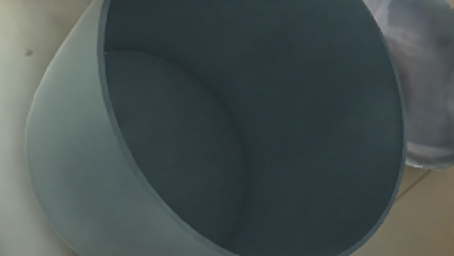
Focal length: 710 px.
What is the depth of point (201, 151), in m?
0.479
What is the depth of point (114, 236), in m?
0.346
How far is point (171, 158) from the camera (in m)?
0.464
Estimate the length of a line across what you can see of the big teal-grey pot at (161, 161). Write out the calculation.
Real size: about 17.9 cm
Edge pixels: (77, 21), (380, 224)
Size in pixels = sqrt((380 - 77)^2 + (224 - 21)^2) = 365 px
